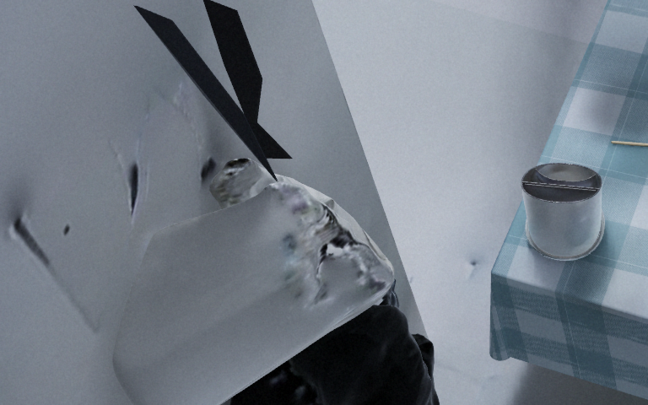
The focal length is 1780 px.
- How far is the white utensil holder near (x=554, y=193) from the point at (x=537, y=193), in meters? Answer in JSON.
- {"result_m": 0.03}
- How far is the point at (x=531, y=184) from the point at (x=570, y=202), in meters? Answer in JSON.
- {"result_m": 0.08}
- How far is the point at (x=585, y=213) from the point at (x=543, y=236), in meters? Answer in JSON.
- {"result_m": 0.09}
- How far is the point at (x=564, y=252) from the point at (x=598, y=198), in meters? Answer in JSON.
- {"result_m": 0.12}
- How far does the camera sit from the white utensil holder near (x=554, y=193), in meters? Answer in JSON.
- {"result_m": 2.59}
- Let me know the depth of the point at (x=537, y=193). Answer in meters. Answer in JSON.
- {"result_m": 2.60}
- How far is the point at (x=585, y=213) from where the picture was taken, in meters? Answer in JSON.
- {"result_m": 2.56}
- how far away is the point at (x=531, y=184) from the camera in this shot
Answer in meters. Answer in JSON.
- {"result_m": 2.57}
